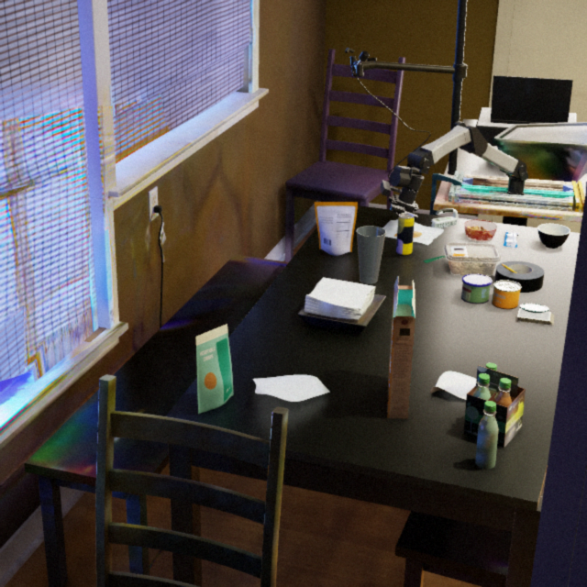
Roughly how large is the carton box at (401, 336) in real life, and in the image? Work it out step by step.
True span ≈ 34.1 cm
Edges: (397, 418), (405, 286)
Span in the image = √((405 - 397)² + (418 - 286)²) = 132 px
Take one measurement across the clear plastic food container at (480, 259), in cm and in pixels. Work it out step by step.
True span ≈ 18.2 cm
Edges: (445, 258), (501, 259)
Span in the image = √((501 - 445)² + (259 - 258)²) = 56 px
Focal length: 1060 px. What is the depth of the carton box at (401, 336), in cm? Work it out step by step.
Depth = focal length × true span / span in the image = 1060 × 34.1 / 132 = 273.8 cm
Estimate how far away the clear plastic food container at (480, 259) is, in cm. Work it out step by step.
Depth = focal length × true span / span in the image = 1060 × 18.2 / 56 = 344.5 cm
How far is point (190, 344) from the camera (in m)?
3.651
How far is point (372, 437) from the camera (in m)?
2.595
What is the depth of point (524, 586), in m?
2.482
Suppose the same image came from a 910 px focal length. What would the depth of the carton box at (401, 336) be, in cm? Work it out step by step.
Depth = focal length × true span / span in the image = 910 × 34.1 / 132 = 235.1 cm
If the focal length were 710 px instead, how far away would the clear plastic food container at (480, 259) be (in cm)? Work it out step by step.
Depth = focal length × true span / span in the image = 710 × 18.2 / 56 = 230.8 cm
